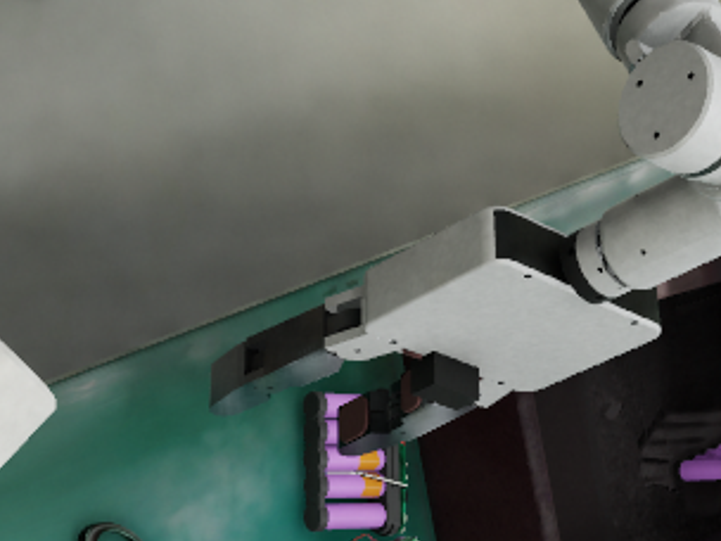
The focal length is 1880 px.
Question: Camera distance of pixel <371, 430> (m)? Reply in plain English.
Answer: It's roughly 1.33 m from the lens.

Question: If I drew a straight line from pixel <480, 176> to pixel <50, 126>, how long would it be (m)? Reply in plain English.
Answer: They're about 0.75 m apart.

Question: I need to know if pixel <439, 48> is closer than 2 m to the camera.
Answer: No.

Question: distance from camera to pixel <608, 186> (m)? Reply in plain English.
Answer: 1.75 m.

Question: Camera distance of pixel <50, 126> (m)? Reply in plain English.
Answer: I'd estimate 2.25 m.

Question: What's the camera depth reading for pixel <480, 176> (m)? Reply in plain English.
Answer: I'd estimate 2.77 m.

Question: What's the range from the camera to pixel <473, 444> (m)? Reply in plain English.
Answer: Roughly 1.50 m from the viewpoint.

